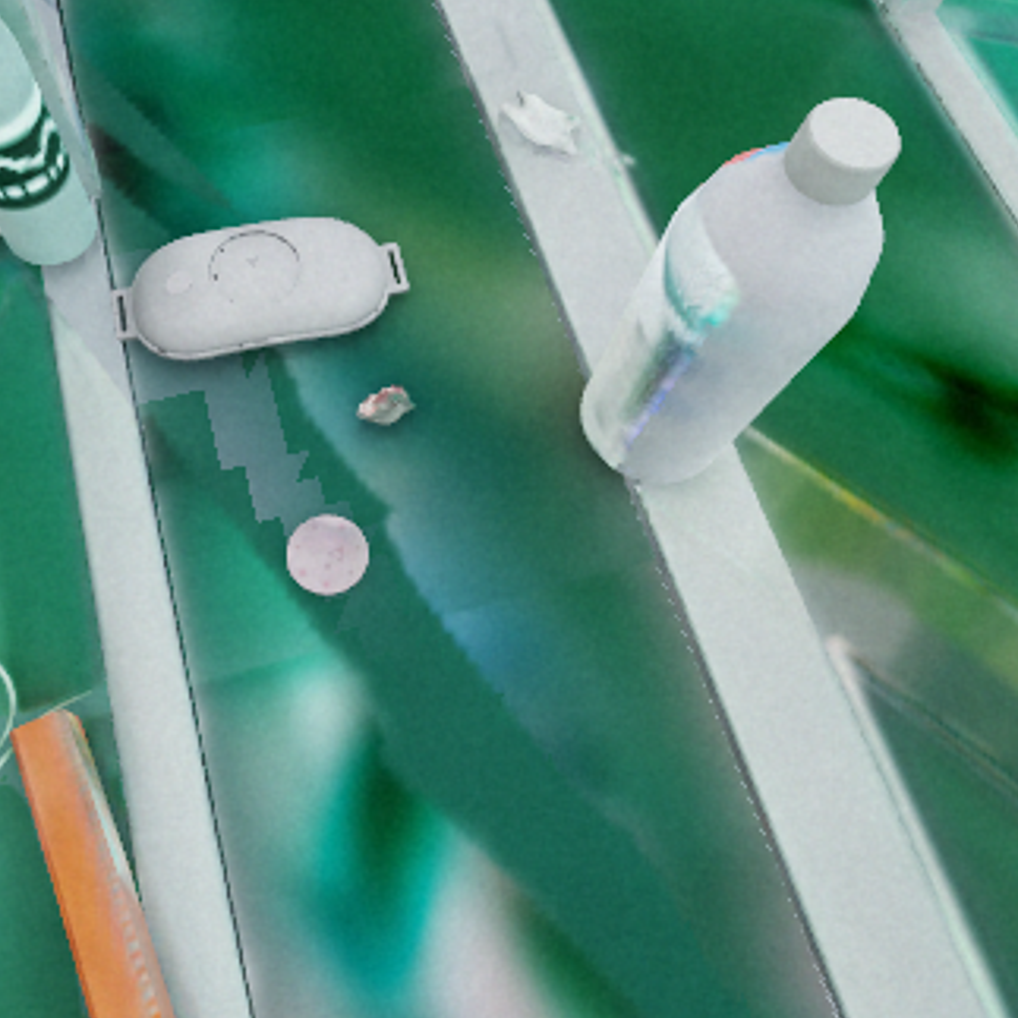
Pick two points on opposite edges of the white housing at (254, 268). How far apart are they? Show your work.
True size ≈ 8.7 cm
Edges: (246, 224), (268, 346)
Apparent size = sqrt((268 - 246)^2 + (346 - 224)^2) = 124 px
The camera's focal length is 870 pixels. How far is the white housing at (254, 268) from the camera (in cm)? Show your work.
Distance from the camera = focal length * true size / apparent size = 870 * 8.7 / 124 = 61.0 cm
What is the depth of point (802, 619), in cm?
53.5
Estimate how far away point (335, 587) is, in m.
0.526
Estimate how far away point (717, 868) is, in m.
0.480
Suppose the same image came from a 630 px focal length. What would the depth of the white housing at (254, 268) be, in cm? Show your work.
Distance from the camera = focal length * true size / apparent size = 630 * 8.7 / 124 = 44.2 cm
